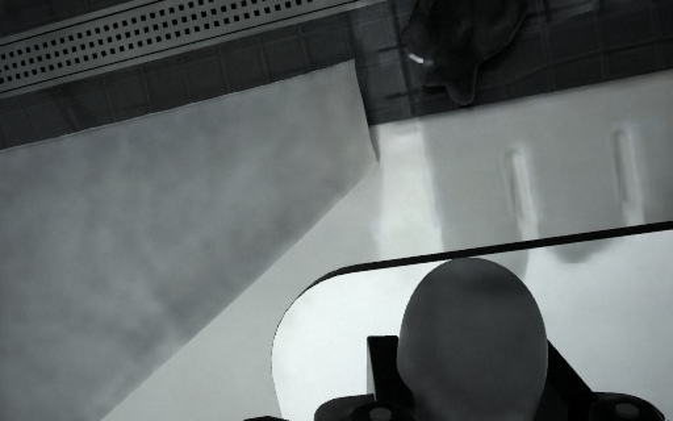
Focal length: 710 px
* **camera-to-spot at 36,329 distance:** 0.252 metres.
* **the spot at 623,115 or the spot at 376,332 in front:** The spot at 376,332.
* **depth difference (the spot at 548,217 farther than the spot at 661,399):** 0.471 metres.
